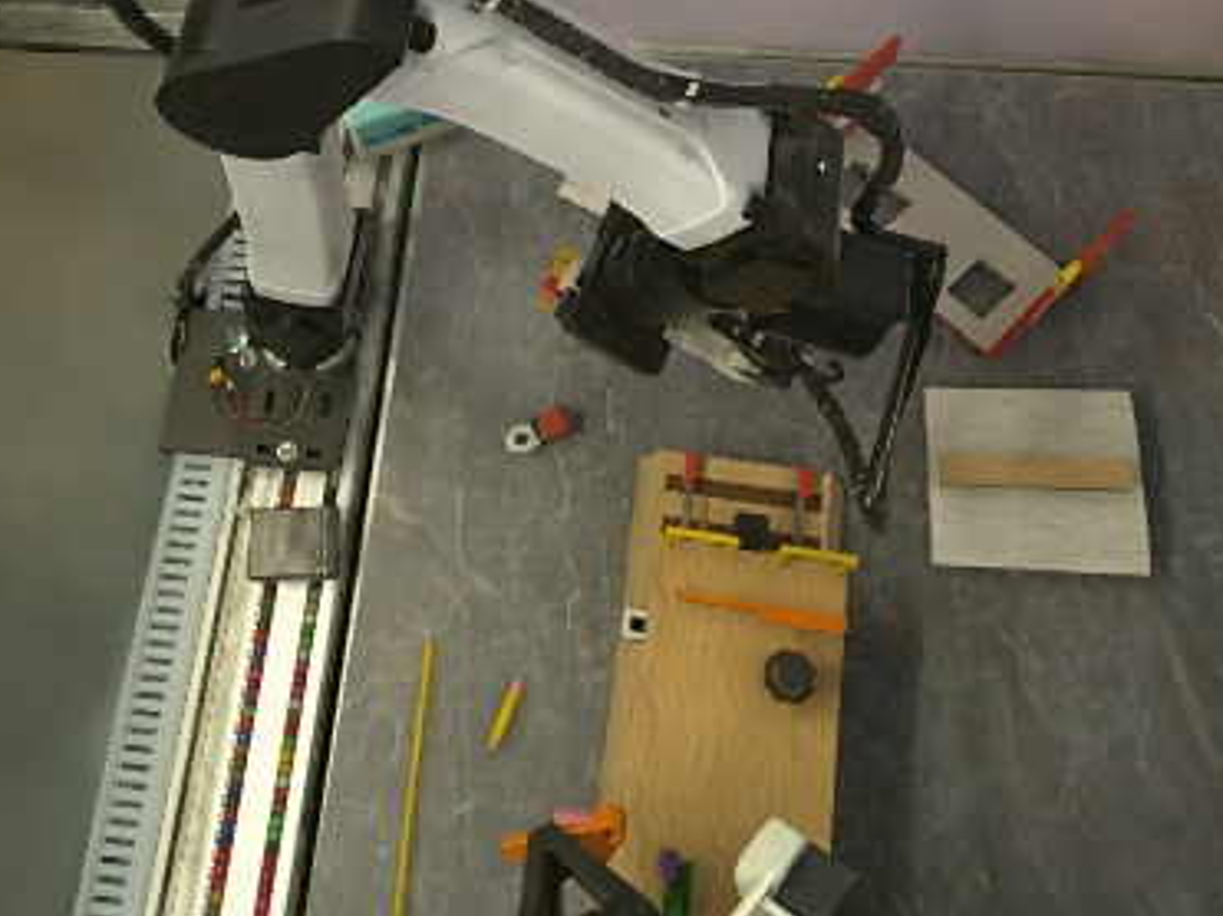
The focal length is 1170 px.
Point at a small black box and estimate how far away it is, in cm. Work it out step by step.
Position in the image: (275, 545)
Opposite edges: (248, 543), (342, 543)
Size in the image = 342 - 248 = 94 px
Actual size ~ 6.3 cm
Depth = focal length * actual size / size in the image = 1170 * 6.3 / 94 = 78.4 cm
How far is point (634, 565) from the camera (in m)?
0.764
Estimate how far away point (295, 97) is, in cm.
45.3
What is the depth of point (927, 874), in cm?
69.2
